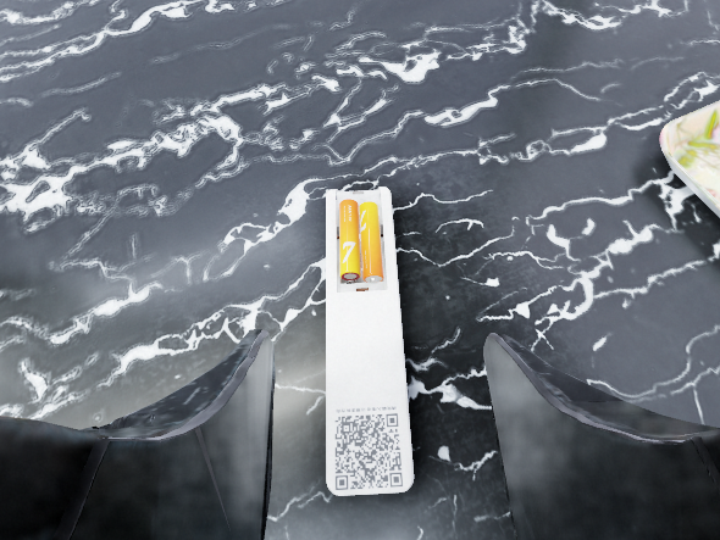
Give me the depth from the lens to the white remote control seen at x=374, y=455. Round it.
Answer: around 7 inches
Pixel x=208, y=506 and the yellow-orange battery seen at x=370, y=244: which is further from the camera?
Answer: the yellow-orange battery seen at x=370, y=244
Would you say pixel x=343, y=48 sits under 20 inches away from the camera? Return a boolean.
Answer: true
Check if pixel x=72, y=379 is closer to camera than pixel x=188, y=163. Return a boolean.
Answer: true
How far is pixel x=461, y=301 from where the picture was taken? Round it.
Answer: around 9 inches
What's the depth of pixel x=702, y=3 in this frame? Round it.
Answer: around 13 inches
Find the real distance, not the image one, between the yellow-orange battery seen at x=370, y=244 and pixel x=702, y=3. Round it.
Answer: around 14 inches
